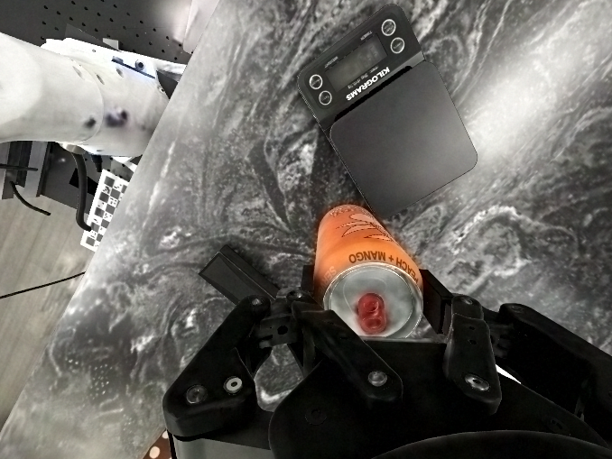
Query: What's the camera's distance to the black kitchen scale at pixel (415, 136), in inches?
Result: 11 in
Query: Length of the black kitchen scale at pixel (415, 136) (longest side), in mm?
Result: 194 mm
